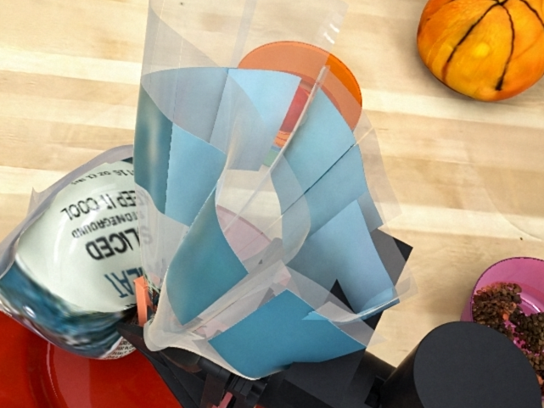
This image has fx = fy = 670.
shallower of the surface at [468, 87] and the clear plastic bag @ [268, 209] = The clear plastic bag @ [268, 209].
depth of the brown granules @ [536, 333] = 571 millimeters.
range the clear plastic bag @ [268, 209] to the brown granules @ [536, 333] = 404 millimeters.
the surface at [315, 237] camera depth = 325 millimeters.
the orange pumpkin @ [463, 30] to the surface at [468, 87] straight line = 62 millimeters.
